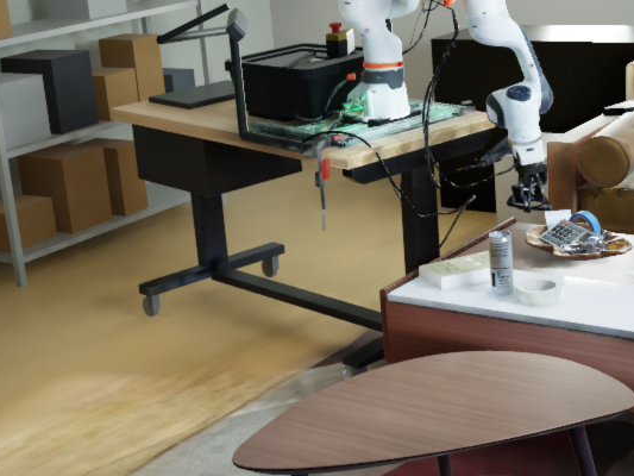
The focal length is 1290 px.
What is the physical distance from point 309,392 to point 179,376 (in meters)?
0.47

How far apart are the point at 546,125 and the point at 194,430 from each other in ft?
7.37

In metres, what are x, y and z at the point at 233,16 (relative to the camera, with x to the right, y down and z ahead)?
(-0.202, -0.538, 3.130)

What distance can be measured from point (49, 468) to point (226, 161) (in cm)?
123.9

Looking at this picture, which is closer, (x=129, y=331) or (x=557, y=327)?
(x=557, y=327)

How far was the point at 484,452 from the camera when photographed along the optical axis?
3320 mm

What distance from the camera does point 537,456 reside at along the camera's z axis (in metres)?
3.28

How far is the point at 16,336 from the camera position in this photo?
4.50 metres

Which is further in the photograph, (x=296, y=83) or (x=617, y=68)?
(x=617, y=68)

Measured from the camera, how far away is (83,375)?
13.445ft

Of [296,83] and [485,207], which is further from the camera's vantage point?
[485,207]

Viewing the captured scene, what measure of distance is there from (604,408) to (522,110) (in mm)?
1206

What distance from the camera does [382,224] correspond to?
5.45 metres

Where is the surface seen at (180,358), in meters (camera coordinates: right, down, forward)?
(-0.441, 0.389, 4.165)

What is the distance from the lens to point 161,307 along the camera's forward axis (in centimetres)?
466.5

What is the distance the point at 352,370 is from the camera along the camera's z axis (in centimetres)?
372.9

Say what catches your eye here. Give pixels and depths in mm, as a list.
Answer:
- silver can (504, 281): 3228 mm
- wooden bowl (615, 248): 3427 mm
- whitish tape roll (529, 294): 3141 mm
- white board (576, 309): 3102 mm

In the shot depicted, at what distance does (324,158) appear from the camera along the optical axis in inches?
140.93
